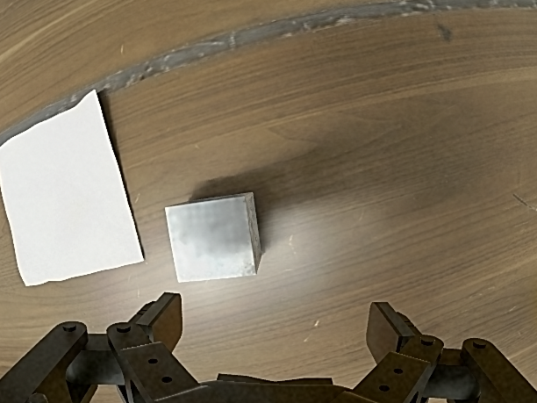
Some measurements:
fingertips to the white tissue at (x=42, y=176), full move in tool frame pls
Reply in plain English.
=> Go 8.7 inches left, 2.7 inches up and 4.5 inches forward.
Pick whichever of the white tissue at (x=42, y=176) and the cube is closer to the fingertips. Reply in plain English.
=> It would be the cube.
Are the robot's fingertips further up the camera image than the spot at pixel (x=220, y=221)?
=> No.
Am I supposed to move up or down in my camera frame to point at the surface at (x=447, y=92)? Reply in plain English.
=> I'd say up.
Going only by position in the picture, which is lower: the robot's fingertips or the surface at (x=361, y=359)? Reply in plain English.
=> The surface at (x=361, y=359) is lower in the picture.
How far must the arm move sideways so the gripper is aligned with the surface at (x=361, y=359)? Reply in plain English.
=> Estimate: 3.0 inches right.
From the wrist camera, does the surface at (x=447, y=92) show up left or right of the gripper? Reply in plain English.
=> Right, judging by the image.
